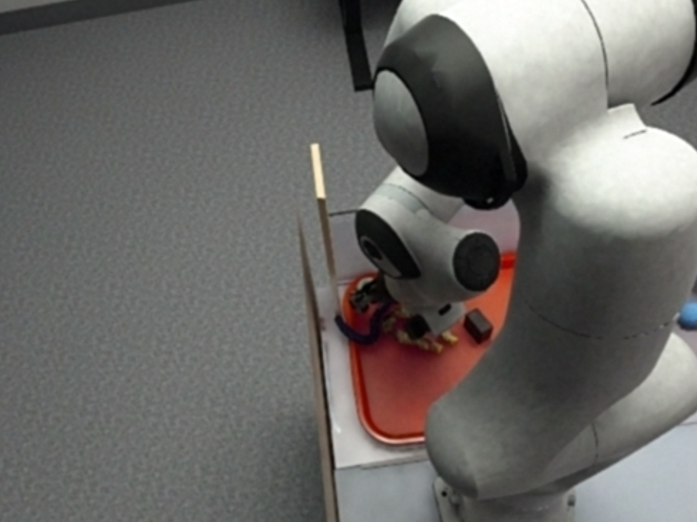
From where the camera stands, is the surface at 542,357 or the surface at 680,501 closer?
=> the surface at 542,357
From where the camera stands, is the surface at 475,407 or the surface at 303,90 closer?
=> the surface at 475,407
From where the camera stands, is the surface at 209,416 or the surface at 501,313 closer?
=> the surface at 501,313
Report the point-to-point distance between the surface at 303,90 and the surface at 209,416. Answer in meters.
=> 1.328 meters
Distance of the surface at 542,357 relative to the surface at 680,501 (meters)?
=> 0.596 meters
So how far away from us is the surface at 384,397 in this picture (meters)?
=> 0.977 meters
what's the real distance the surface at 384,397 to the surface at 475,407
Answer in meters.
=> 0.456 meters
